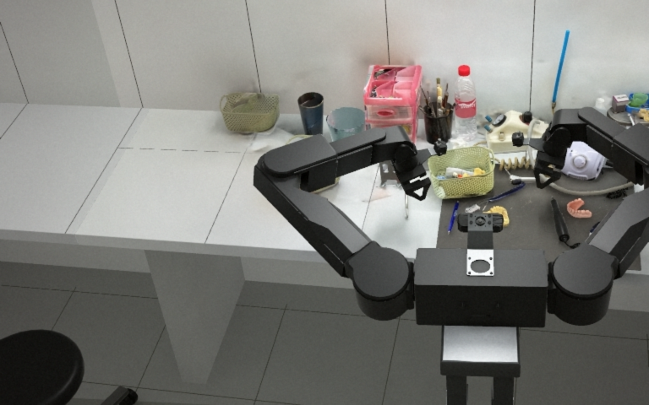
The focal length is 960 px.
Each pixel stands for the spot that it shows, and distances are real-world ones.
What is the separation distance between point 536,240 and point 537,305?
0.52 m

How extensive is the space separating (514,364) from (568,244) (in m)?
0.59

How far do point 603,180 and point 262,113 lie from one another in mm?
1028

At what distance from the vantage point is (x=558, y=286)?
1.89 meters

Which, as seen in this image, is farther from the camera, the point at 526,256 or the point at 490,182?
the point at 490,182

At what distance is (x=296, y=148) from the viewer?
2.17 metres

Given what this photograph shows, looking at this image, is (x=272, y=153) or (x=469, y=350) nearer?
(x=469, y=350)

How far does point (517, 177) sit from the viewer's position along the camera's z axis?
101.54 inches

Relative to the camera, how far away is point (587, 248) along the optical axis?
76.18 inches

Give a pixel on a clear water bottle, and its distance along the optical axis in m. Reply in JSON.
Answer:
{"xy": [461, 90], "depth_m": 2.655}

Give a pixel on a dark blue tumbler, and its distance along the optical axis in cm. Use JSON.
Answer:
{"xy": [315, 100], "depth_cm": 281.9}

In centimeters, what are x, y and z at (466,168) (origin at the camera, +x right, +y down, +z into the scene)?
(38.4, -9.3, 261.5)

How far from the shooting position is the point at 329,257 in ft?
6.71

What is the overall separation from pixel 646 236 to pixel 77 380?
1.50m

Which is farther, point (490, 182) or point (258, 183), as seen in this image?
point (490, 182)

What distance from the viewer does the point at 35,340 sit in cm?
266.5

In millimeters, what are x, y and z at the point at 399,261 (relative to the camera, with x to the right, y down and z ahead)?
(152, 121, 1964)

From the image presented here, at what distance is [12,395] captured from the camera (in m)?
2.52

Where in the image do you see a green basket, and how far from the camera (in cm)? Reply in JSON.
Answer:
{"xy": [242, 116], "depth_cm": 284.0}

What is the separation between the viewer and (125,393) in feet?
9.88

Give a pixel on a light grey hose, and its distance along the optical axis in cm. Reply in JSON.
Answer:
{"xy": [569, 192], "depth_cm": 252.0}
